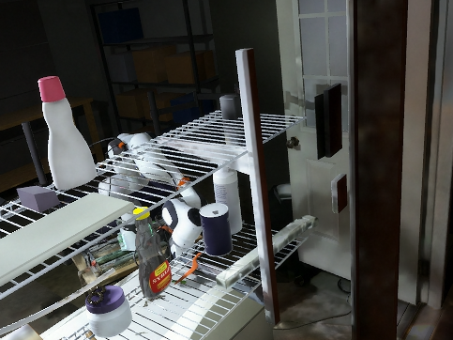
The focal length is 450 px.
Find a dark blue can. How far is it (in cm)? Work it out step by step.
Location: (216, 212)
Endpoints: (213, 202), (219, 256)
Size in pixels = √((219 − 213)² + (256 − 202)²) = 54 px
Physical size ≈ 15.9 cm
Depth = focal length × physical size / size in pixels = 450 × 15.9 / 54 = 132.5 cm
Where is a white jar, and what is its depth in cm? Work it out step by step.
Location: (116, 318)
Endpoints: (90, 327), (131, 312)
Size in pixels = √((131 − 90)² + (327 − 312)²) = 44 px
Physical size ≈ 9.9 cm
Depth = focal length × physical size / size in pixels = 450 × 9.9 / 44 = 101.2 cm
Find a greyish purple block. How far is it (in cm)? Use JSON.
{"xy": [40, 201], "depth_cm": 85.1}
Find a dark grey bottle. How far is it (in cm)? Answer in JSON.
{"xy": [152, 267], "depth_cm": 116.2}
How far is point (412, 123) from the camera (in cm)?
214.3
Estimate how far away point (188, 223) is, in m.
1.55
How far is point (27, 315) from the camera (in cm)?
324.3
